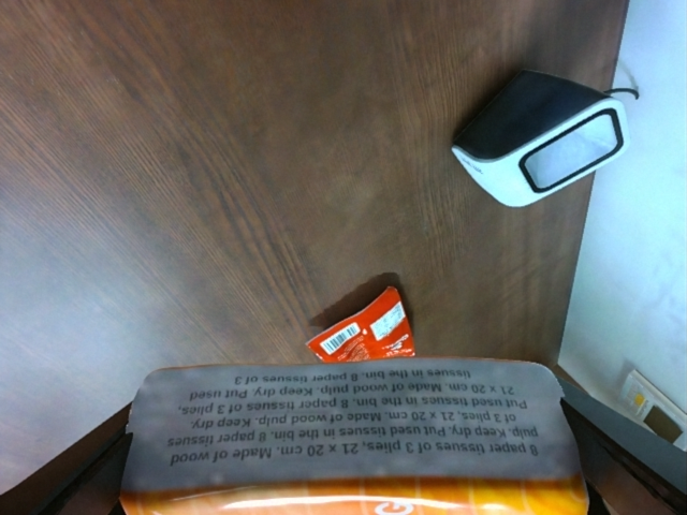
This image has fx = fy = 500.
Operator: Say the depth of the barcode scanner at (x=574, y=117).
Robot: The scene depth at the barcode scanner at (x=574, y=117) is 39.1 cm.
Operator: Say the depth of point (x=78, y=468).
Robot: The scene depth at point (x=78, y=468) is 6.6 cm.
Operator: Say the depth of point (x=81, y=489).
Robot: The scene depth at point (x=81, y=489) is 6.3 cm.
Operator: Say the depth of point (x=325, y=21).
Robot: The scene depth at point (x=325, y=21) is 32.4 cm.
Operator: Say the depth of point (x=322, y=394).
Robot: The scene depth at point (x=322, y=394) is 8.2 cm.
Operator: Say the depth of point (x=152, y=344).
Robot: The scene depth at point (x=152, y=344) is 42.8 cm.
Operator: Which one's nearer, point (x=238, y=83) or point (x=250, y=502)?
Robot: Looking at point (x=238, y=83) and point (x=250, y=502), the camera sits closer to point (x=250, y=502).
